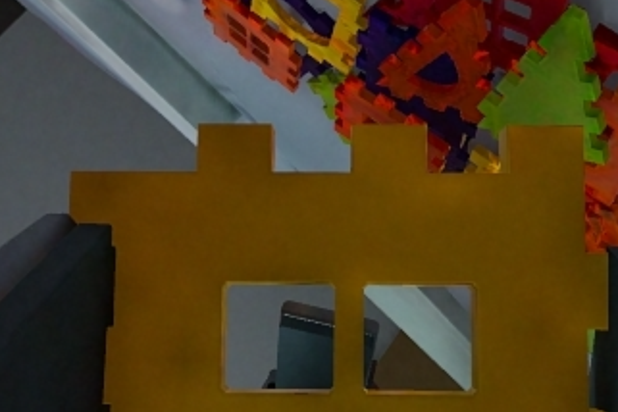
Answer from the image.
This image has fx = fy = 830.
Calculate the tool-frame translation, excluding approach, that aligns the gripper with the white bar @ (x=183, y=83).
left: 8.6 cm; down: 3.0 cm
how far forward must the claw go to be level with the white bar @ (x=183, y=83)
36.0 cm
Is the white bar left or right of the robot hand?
left
